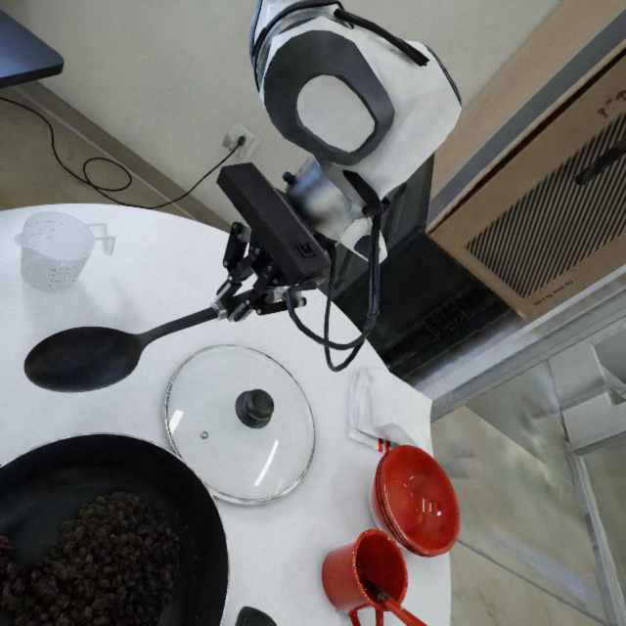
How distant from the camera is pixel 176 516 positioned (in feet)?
1.618

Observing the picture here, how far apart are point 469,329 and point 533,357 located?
0.170 m

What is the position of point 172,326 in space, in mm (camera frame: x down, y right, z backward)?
(15, -159, -485)

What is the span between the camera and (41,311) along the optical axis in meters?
0.565

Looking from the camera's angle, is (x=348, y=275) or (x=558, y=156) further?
(x=348, y=275)

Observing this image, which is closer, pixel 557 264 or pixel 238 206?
pixel 238 206

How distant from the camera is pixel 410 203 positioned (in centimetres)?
124.1

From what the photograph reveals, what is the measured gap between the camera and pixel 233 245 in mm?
515

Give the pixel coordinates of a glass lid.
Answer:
[249, 463]

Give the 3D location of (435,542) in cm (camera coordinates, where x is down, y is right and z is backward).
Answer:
(35.3, 18.9, -65.8)

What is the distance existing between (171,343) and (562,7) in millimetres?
1356

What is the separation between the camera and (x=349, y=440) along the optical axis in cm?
74.4

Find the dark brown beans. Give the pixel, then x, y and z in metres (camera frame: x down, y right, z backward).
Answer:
(162,530), at (0.247, -0.170, -0.485)

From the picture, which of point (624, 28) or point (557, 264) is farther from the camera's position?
point (557, 264)

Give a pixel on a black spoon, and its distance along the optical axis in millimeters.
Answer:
(109, 359), 460 millimeters

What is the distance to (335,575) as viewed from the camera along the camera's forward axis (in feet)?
1.807

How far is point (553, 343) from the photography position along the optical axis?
3.429ft

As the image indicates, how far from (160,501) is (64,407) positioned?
6.40 inches

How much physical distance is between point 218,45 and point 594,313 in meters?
1.455

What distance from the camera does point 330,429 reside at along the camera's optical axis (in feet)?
2.404
